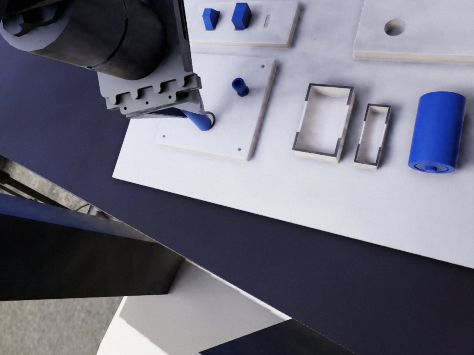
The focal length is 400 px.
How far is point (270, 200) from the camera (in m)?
0.377
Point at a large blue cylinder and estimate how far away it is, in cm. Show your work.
Pixel: (430, 132)
Edge pixels: (430, 172), (443, 91)
Apparent span = √((443 − 430)² + (172 − 91)²) = 82 px
True span ≈ 6.3 cm
Distance from the camera = focal length × true span / apparent span = 400 × 6.3 / 82 = 30.7 cm
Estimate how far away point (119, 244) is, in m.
0.845
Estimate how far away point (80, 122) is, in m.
0.516
